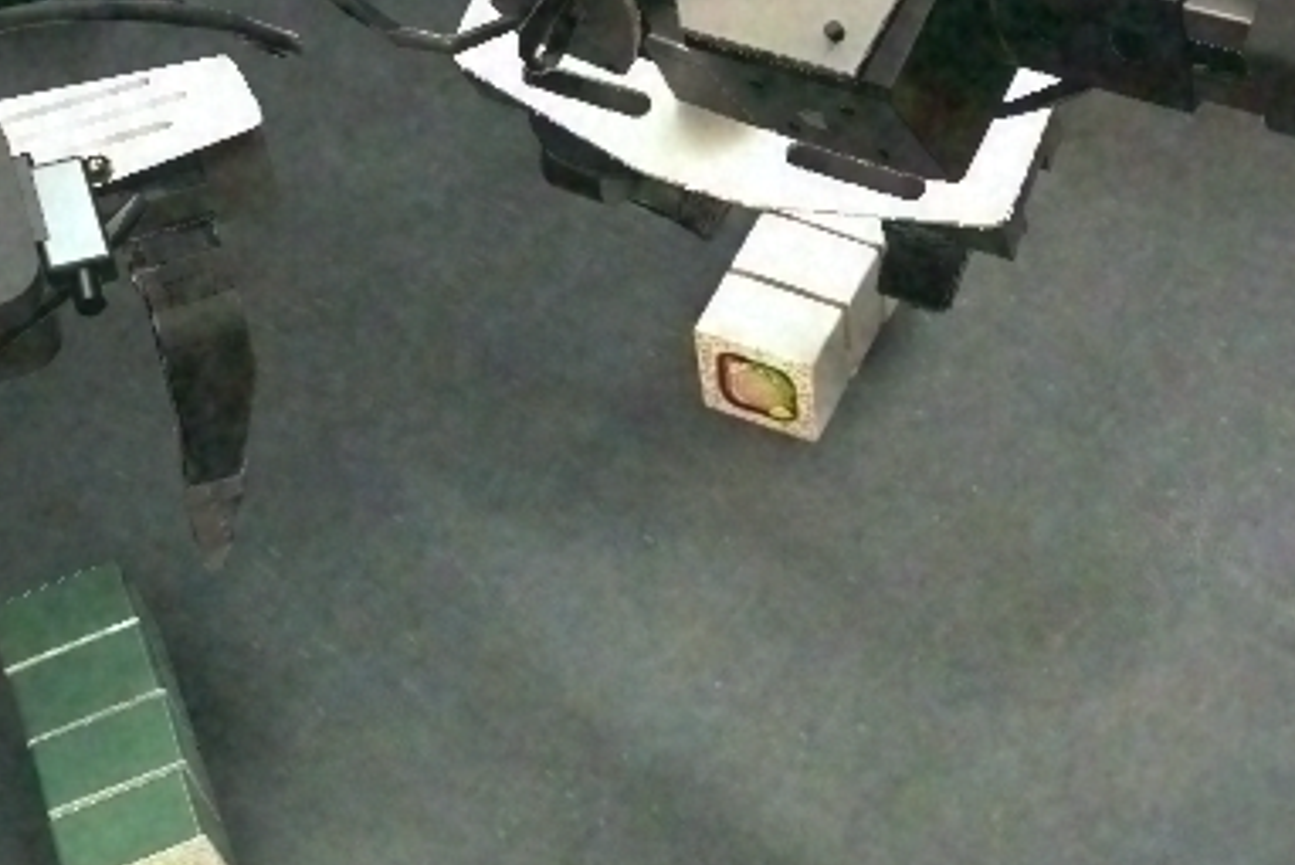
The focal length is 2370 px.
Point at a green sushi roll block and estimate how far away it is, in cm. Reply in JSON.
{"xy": [72, 622], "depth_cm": 61.4}
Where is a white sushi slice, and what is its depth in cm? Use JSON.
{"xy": [855, 266], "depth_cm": 65.7}
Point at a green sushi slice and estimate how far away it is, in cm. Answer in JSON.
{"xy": [76, 751], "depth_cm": 59.3}
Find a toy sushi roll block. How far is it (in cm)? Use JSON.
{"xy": [740, 357], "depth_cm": 65.2}
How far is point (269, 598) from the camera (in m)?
0.659
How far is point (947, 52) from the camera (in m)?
0.408
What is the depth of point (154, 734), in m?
0.594
